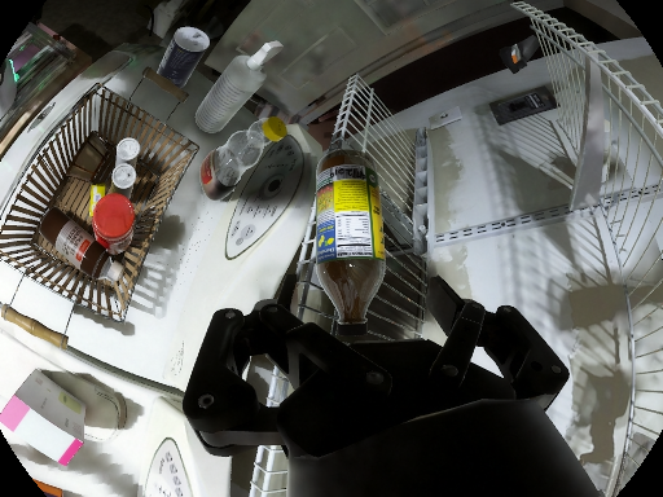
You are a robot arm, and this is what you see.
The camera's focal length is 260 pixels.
The gripper's remaining advance to be level with the bottle at (356, 236) is 0.068m.
The alignment correction needed for the brown bottle at (56, 225) in the end effector's frame is 0.429m left and 0.033m up.
Measured sideways from the fingers, the position of pixel (422, 198) is 0.197m right.
The in-plane displacement between the gripper axis and pixel (192, 452) amounts to 0.239m left and 0.318m down.
Measured at the fingertips, my distance to pixel (604, 295) is 0.438m.
Along where the gripper points, the separation between its tips and the brown bottle at (56, 225) is 0.094m.
The fingertips would come level with pixel (192, 452) after a forward move of 0.015m.
As shown by the wrist cam, the gripper reaches the bottle at (356, 236) in aim by moving up.
